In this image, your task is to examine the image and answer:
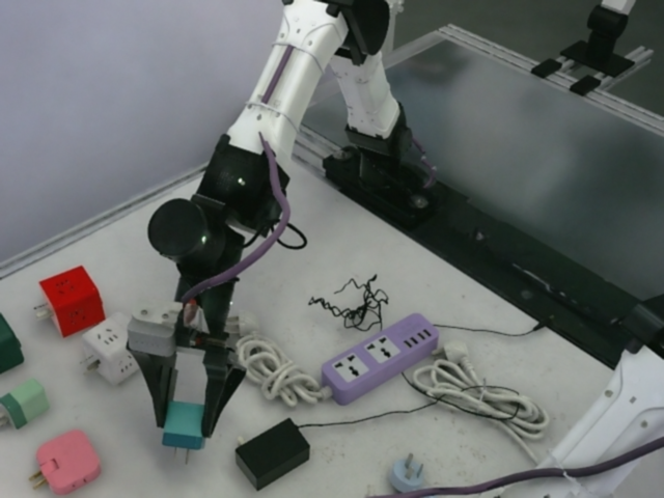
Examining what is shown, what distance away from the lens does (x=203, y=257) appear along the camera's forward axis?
72.7cm

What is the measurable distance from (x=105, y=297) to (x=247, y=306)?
19.7 cm

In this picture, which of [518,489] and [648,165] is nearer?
[518,489]

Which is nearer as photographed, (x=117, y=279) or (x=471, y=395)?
(x=471, y=395)

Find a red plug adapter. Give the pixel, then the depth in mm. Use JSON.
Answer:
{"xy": [75, 315], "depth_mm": 987}

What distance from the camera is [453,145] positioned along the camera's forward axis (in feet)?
4.410

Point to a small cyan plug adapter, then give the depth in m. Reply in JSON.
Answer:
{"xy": [188, 424], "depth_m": 0.787}

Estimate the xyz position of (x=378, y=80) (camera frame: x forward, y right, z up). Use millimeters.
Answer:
(1004, 60, 220)

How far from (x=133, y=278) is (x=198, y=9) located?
17.12 inches

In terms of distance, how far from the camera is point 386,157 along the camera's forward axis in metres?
1.169

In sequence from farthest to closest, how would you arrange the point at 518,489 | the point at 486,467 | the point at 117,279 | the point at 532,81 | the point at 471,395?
the point at 532,81 > the point at 117,279 > the point at 471,395 > the point at 486,467 > the point at 518,489

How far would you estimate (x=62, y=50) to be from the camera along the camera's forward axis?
1.063 meters

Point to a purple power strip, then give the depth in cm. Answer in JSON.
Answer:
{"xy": [404, 334], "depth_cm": 97.7}

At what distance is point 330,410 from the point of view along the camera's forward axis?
0.929 metres

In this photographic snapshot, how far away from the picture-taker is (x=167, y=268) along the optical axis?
110.3 centimetres

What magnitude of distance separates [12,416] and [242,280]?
0.349m

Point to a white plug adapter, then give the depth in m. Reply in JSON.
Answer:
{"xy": [120, 361], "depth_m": 0.928}

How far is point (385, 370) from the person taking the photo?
943mm

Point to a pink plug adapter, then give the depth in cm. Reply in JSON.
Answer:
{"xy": [61, 450], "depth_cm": 86.0}

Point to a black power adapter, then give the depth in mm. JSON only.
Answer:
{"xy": [283, 455], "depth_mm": 846}

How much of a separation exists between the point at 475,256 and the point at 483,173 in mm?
210

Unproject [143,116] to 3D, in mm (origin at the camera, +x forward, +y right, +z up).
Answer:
(1225, -300, 211)

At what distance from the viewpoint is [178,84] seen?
124.4 cm
